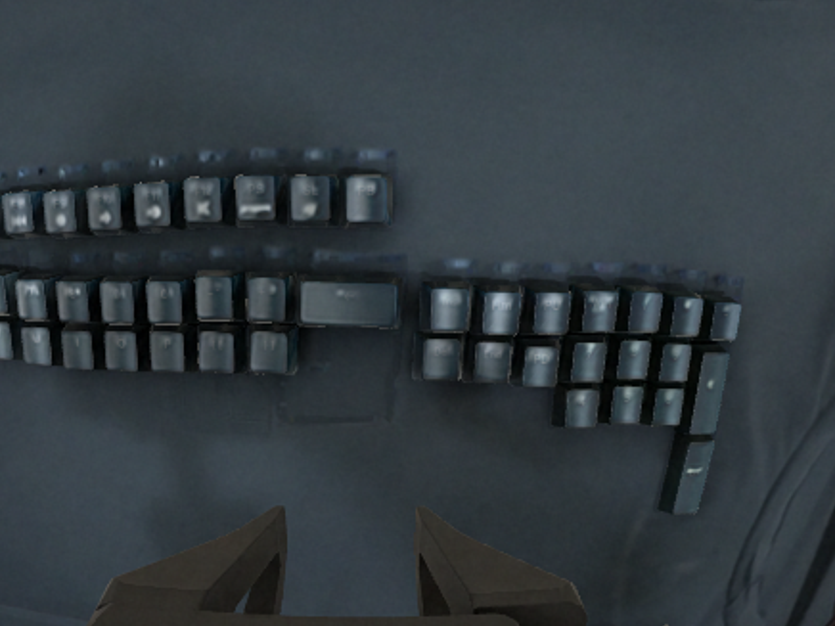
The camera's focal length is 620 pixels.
How wide is the backspace keycap near 374,299 from the gripper's point of view (cm)? Digits only. -> 1.7
what's the real distance the numpad enter keycap near 696,460 to the backspace keycap near 374,299
Give it in cm. Digits only. -> 14.7
What is the maximum extent of the backspace keycap near 374,299 (cm)? Digits only. -> 3.5
